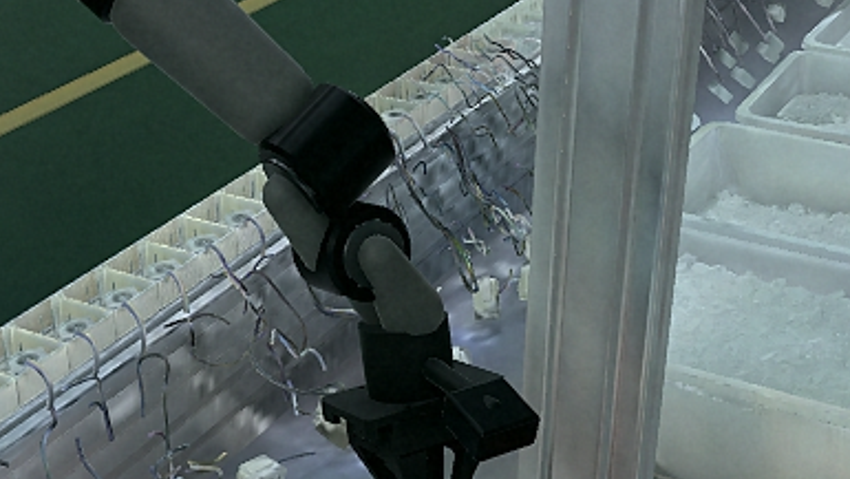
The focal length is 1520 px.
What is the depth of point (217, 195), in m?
1.188
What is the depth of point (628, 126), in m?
0.862
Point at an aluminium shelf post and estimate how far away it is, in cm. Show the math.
Location: (608, 387)
Endpoints: (532, 200), (682, 215)
Size in pixels = √((682 - 532)² + (215 - 200)²) = 151 px
Real size ≈ 8.9 cm
Distance from the camera = focal length · real size / size in pixels = 1520 · 8.9 / 151 = 89.6 cm
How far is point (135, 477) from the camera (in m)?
1.052
